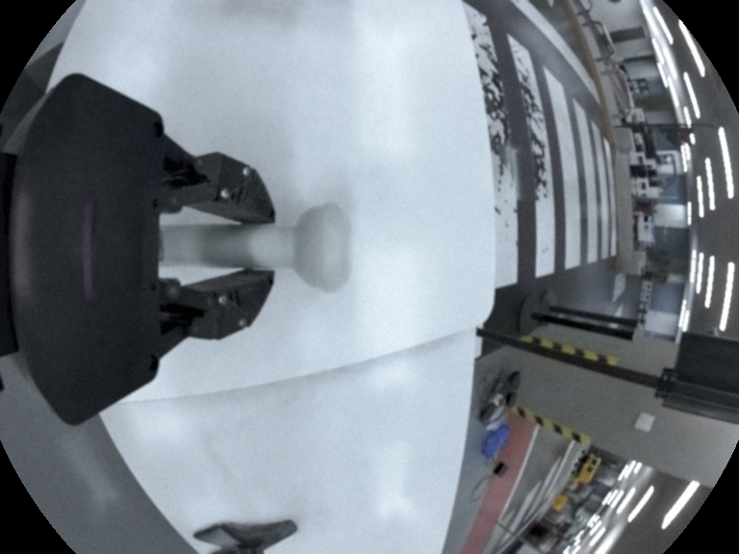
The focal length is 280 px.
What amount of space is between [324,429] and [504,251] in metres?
1.689

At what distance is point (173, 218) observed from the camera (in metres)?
0.195

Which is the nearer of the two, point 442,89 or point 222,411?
point 222,411

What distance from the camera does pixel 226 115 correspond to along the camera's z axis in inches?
8.05

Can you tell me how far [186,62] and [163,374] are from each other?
30.2 cm

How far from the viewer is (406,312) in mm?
333

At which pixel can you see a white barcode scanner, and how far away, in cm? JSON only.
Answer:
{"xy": [303, 245], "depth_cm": 16.8}

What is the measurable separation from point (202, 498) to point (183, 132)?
0.452 meters

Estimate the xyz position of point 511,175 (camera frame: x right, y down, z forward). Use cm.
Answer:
(98.2, -70.2, 166.7)

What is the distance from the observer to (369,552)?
1.428 ft

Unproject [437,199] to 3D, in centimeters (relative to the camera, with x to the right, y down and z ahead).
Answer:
(8.7, -9.9, 34.0)

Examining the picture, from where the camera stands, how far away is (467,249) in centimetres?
37.8

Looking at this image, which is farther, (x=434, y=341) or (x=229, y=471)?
(x=434, y=341)

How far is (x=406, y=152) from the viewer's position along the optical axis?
1.012 ft

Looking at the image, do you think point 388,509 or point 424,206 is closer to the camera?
point 424,206

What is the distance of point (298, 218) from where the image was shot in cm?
18.2

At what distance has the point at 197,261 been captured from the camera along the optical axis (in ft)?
0.500

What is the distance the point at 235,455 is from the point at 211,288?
0.290 m
